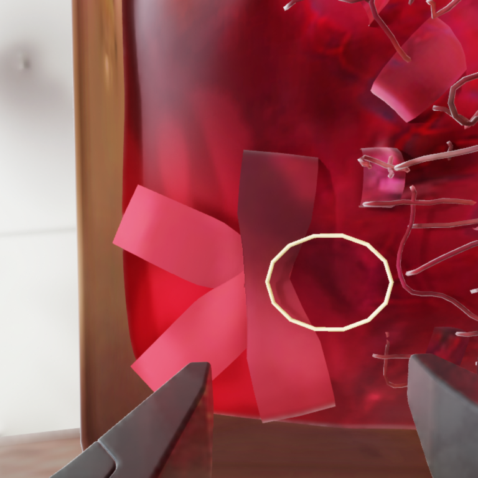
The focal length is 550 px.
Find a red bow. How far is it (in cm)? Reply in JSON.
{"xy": [242, 290], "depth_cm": 13.8}
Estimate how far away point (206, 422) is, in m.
0.092
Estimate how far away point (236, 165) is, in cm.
14.7
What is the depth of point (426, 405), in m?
0.096
